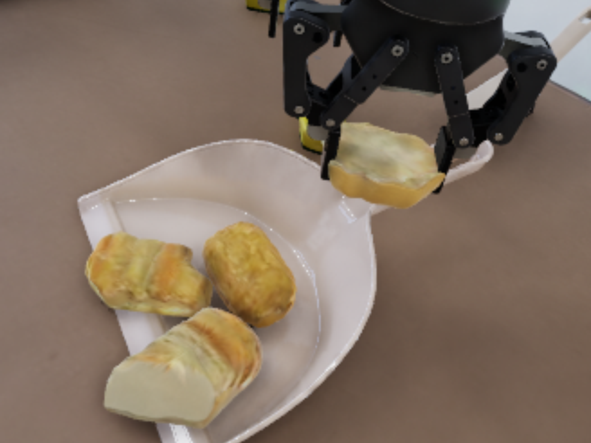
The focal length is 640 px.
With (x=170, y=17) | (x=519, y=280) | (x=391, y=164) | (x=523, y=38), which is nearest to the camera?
(x=523, y=38)

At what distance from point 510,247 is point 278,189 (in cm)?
20.1

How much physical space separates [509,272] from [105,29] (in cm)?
48.3

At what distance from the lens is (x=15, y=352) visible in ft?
1.34

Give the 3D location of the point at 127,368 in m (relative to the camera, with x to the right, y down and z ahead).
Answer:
(-0.096, 0.083, 0.372)

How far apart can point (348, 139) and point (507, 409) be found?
0.21m

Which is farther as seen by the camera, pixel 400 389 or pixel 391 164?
pixel 400 389

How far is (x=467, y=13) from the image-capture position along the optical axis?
0.28 meters

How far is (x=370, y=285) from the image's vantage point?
0.41m

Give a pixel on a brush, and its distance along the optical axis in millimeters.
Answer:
(575, 26), 683 millimeters

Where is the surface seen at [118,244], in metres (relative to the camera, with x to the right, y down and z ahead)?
(-0.120, 0.015, 0.438)

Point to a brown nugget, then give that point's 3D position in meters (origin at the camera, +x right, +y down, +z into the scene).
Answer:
(258, 262), at (-0.024, 0.027, 0.429)

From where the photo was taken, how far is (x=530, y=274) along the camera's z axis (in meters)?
0.51

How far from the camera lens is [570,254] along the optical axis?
531 millimetres

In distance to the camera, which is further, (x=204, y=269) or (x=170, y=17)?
(x=170, y=17)

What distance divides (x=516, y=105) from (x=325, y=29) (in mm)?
111

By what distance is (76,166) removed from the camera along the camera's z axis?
0.53m

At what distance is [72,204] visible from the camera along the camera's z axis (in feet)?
1.65

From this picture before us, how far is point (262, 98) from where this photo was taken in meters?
0.63
